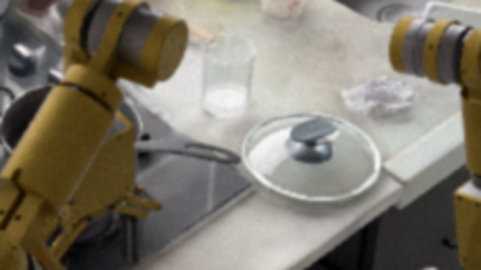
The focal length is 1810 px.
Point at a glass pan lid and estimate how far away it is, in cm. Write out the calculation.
Position in the image: (335, 162)
Edges: (243, 159), (380, 159)
Apparent size = 380 − 243 = 137 px
Real size ≈ 17.0 cm
Distance = focal length × real size ÷ apparent size = 1810 × 17.0 ÷ 137 = 224.6 cm
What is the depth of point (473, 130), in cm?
191.1
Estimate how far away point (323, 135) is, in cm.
221.6
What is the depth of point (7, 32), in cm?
248.4
